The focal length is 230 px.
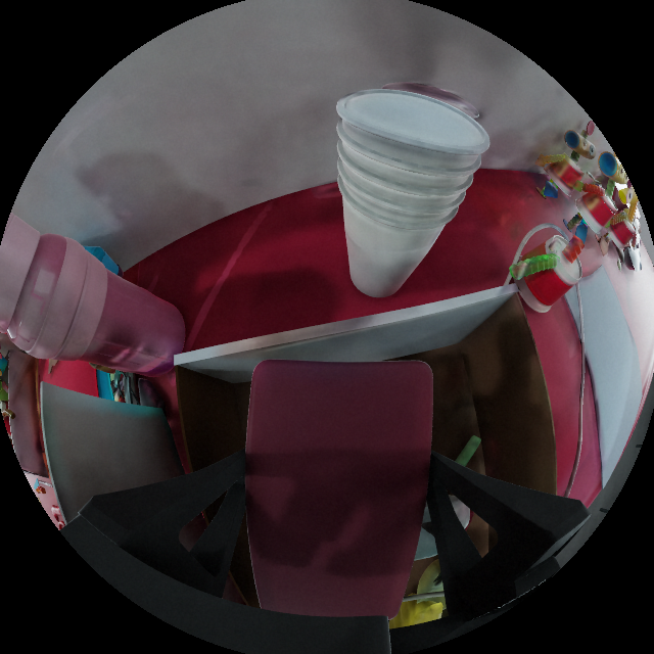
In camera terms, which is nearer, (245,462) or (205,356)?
(245,462)

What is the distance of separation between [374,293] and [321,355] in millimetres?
92

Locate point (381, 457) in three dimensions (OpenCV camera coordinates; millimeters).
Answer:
(22, 53, 83)

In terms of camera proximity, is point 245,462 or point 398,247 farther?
point 398,247

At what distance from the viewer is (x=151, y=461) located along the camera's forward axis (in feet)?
0.457

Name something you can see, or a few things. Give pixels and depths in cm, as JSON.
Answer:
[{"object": "pink water bottle", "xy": [103, 307], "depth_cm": 11.1}, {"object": "smartphone", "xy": [358, 466], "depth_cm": 8.2}, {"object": "red cup toy", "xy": [548, 189], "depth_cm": 23.4}, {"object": "white sheet", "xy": [587, 309], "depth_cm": 20.0}]

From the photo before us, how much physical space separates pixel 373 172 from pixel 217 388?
0.582 ft

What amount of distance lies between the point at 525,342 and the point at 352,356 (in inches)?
5.11

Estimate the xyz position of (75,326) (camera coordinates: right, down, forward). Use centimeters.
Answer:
(-16.4, 0.0, 8.7)

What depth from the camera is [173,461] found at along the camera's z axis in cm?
16.8

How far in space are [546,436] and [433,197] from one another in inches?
6.83

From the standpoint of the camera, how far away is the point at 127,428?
5.07 inches

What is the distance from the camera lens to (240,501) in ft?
0.243

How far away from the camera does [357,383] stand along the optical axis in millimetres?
91

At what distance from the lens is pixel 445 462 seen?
0.241 ft

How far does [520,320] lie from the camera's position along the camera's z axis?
12.2cm

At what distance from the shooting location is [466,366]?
192mm

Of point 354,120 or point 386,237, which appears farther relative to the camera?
point 386,237
